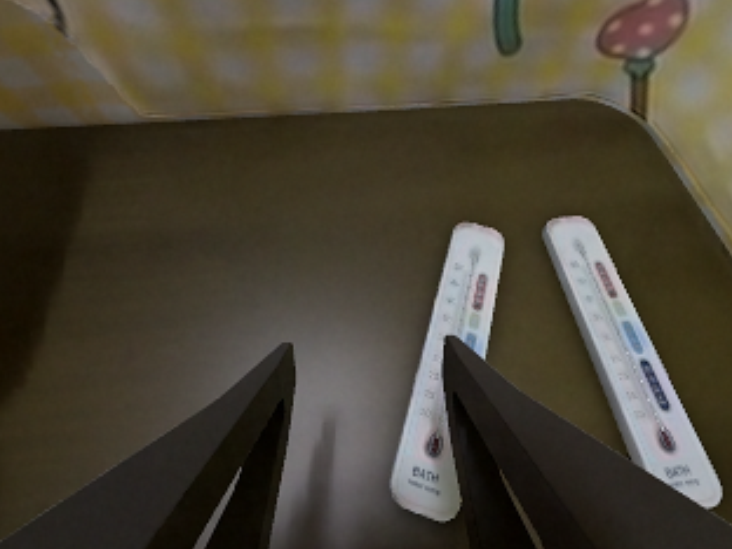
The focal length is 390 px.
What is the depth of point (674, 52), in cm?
25.7
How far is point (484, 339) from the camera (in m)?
0.194
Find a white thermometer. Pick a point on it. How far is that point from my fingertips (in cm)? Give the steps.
Where the fingertips would meet: at (367, 358), depth ≈ 11.1 cm
White thermometer: at (625, 369), depth ≈ 19.0 cm
Forward = object depth - fingertip depth = 19.0 - 11.1 = 7.9 cm
Right of the fingertips ≈ 12.4 cm
Down from the fingertips ≈ 3.2 cm
Straight-line distance = sqrt(forward^2 + right^2 + down^2) = sqrt(7.9^2 + 12.4^2 + 3.2^2) = 15.0 cm
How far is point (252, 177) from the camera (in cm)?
25.4
